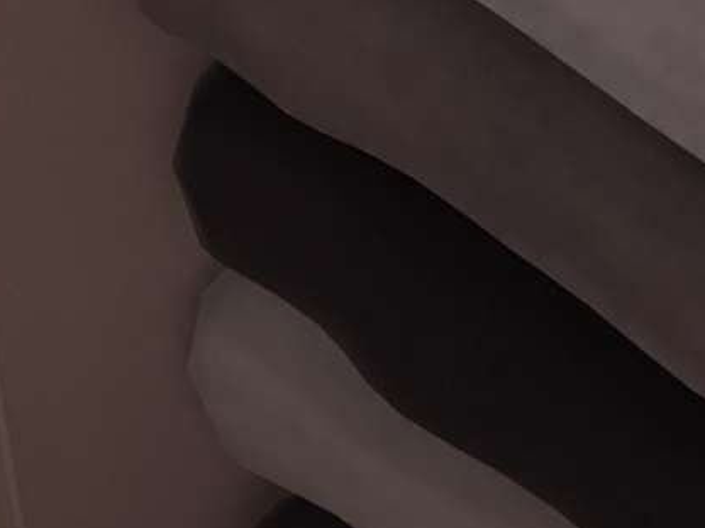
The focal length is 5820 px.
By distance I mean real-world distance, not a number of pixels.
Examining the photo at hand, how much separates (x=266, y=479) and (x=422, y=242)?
177 mm

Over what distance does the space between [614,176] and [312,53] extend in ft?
0.344

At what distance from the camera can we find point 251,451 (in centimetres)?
125.1

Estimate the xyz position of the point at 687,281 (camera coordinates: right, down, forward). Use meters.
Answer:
(0.058, 0.003, 1.015)

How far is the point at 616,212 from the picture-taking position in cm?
103.6

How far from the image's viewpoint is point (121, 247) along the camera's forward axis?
1.272 m

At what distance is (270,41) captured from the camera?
1.135 metres

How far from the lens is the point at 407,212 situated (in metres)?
1.161

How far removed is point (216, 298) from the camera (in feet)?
4.124

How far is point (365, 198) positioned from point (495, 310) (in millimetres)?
54

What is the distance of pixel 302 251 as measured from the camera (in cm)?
118.7

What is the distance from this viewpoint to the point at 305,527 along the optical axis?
49.46 inches

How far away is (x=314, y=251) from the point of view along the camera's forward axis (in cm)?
118.3

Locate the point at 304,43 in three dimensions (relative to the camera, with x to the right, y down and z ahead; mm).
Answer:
(-9, -43, 1128)

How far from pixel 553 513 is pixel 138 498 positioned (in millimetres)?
166

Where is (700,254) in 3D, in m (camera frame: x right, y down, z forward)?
(0.061, -0.002, 1.012)
